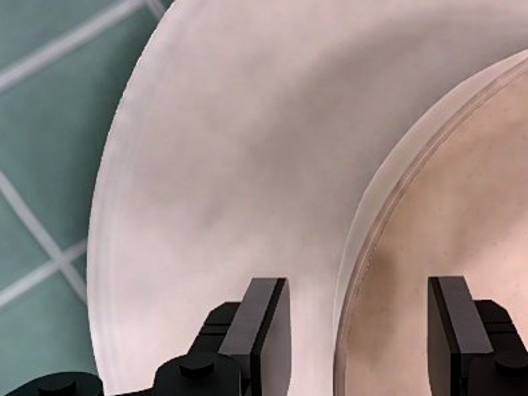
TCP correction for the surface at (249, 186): 2.4 centimeters left and 2.4 centimeters up.
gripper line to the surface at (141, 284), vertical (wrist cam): 0.6 centimeters up.
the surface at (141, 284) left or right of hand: Left.
